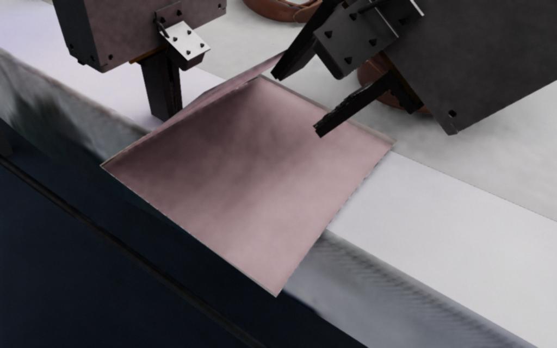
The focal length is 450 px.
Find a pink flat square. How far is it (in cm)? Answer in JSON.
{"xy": [248, 133], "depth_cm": 44.9}
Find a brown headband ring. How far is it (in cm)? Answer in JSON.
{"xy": [259, 7], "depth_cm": 62.6}
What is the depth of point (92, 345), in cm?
103.6
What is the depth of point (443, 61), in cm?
21.8
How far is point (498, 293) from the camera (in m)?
0.333
